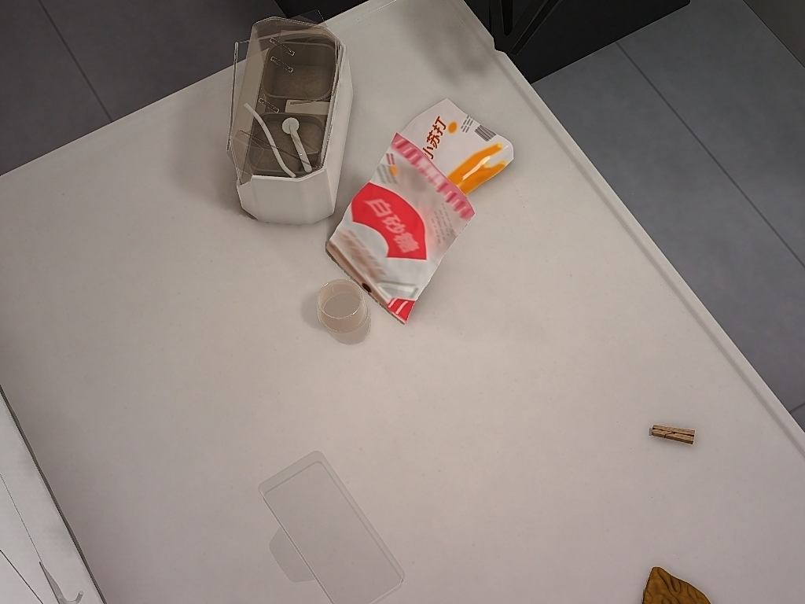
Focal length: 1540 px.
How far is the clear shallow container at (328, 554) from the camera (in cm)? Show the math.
Real span ≈ 8.5 cm
Opposite edges: (281, 570), (363, 512)
Span in pixels = √((363 − 281)² + (570 − 512)²) = 100 px
Depth = focal length × real span / span in pixels = 1540 × 8.5 / 100 = 130.9 cm
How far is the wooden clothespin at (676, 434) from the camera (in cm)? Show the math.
Real span ≈ 3.6 cm
Opposite edges: (652, 431), (694, 437)
Span in pixels = √((694 − 652)² + (437 − 431)²) = 42 px
Depth = focal length × real span / span in pixels = 1540 × 3.6 / 42 = 132.0 cm
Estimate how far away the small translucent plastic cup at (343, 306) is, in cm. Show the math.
Real span ≈ 5.9 cm
Opposite edges: (343, 278), (343, 342)
Span in pixels = 342 − 278 = 64 px
Depth = focal length × real span / span in pixels = 1540 × 5.9 / 64 = 142.0 cm
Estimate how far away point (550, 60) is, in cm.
254.9
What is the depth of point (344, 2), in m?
2.294
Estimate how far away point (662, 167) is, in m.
2.481
